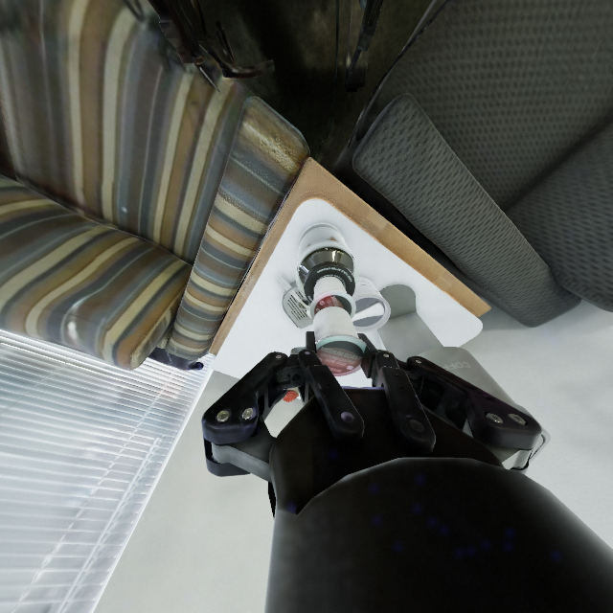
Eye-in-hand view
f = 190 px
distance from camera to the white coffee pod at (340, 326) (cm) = 15
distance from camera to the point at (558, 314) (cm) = 55
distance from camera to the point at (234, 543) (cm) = 64
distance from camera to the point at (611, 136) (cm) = 42
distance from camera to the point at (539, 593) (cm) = 2
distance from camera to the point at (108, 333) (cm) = 45
